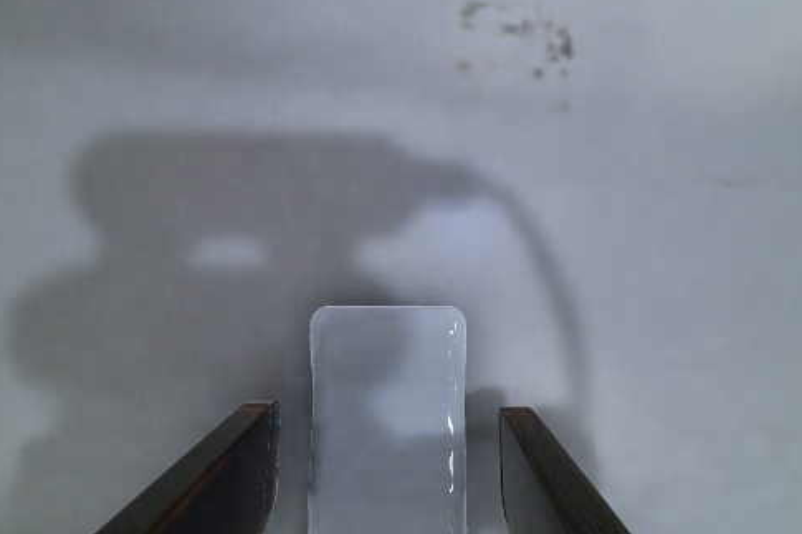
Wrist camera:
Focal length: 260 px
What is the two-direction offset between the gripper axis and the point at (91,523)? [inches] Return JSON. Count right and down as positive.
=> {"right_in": -2.9, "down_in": 0.9}
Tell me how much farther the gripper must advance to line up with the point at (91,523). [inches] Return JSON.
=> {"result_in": 0.3}
